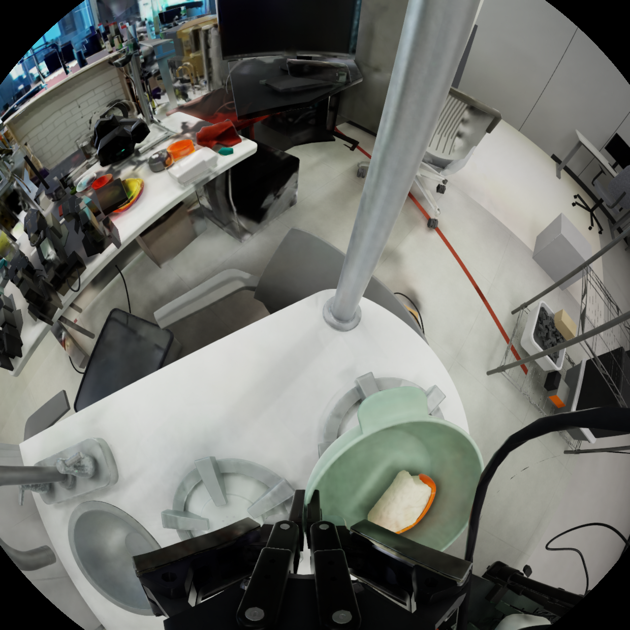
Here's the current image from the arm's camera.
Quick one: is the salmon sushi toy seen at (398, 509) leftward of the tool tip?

No

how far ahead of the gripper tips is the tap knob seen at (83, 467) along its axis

About 1.4 inches, forward only.

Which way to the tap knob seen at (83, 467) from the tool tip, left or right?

Pretty sure it's left.

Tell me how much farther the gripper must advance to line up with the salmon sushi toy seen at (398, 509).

Around 0.2 inches forward.

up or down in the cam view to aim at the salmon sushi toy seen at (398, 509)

Go down to aim at the salmon sushi toy seen at (398, 509).

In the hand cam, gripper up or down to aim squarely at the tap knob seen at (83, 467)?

Nudge it down.

